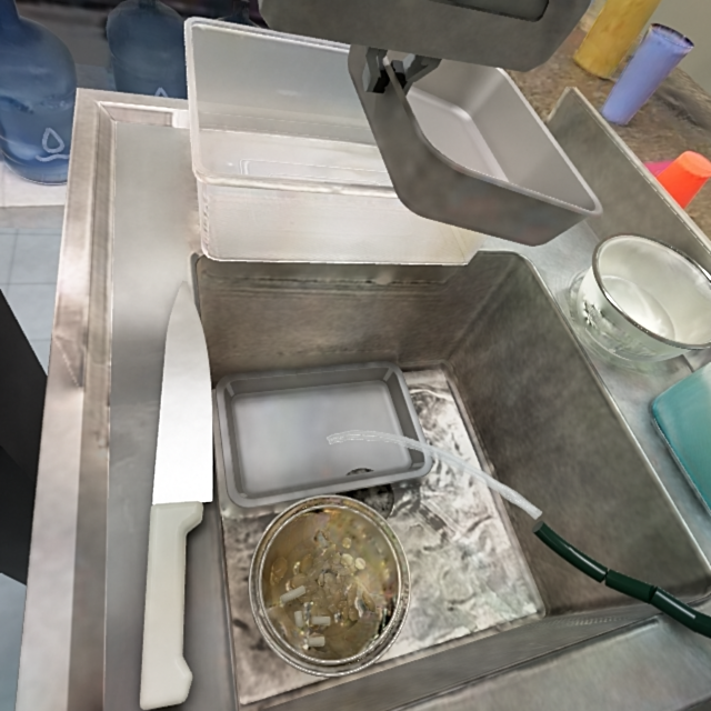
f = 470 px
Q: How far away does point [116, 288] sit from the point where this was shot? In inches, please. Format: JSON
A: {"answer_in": 18.1}
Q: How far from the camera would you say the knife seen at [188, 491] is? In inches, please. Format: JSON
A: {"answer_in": 14.3}
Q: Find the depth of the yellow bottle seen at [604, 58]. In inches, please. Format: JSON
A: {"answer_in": 39.4}
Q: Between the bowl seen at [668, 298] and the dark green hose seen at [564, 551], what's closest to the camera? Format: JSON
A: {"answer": "dark green hose"}
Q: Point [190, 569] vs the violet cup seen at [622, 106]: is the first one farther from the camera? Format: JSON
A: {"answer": false}
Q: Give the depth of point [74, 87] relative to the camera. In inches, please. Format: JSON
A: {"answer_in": 54.7}
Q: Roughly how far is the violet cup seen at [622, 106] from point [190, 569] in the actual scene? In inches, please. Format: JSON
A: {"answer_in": 40.6}
